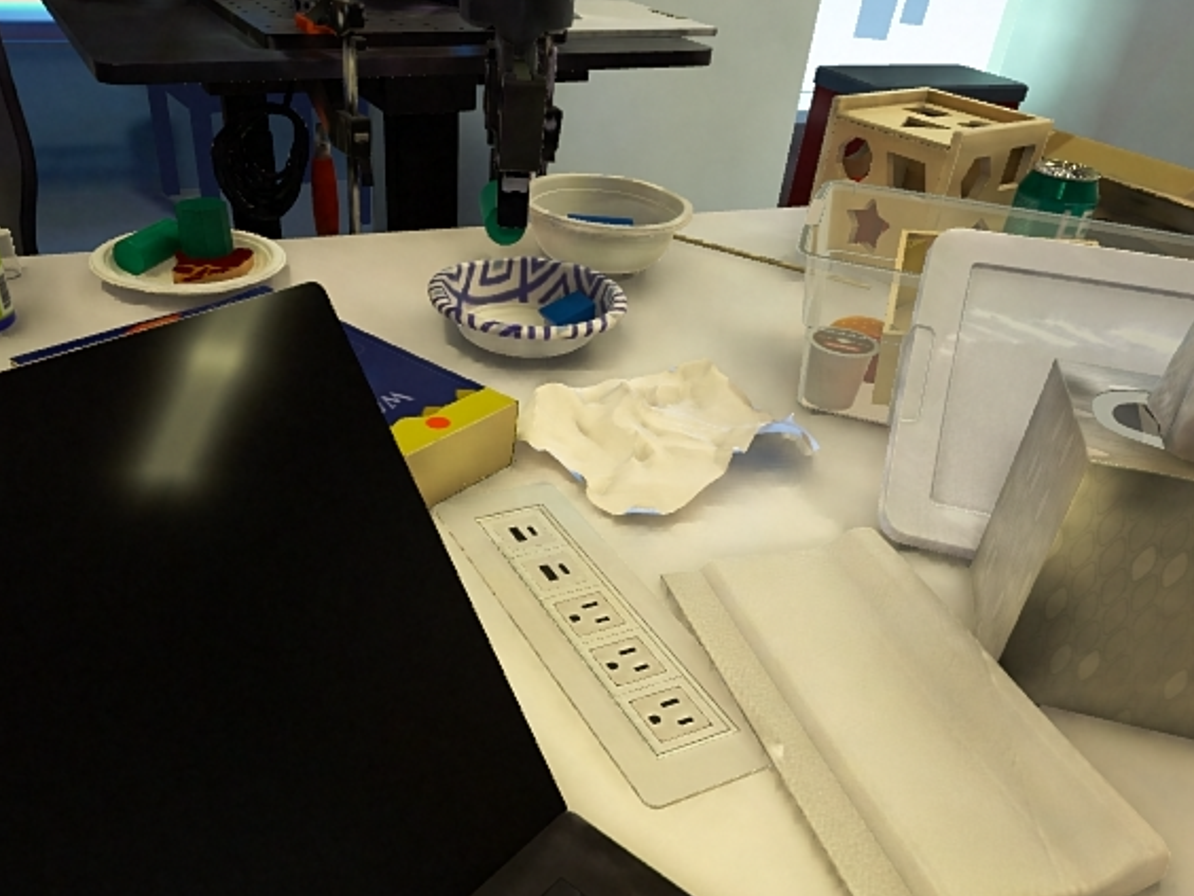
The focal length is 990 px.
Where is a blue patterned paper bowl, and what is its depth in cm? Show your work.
Position in the image: (502, 284)
Endpoints: (433, 307), (626, 307)
Size in the image = 626 - 433 = 193 px
True size ≈ 14.3 cm
Distance from the camera = focal length · true size / size in the image = 990 · 14.3 / 193 = 73.4 cm
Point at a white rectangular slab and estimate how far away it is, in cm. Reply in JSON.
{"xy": [826, 678], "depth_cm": 46.0}
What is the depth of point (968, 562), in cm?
56.9
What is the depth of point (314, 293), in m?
0.347
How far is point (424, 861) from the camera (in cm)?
34.2
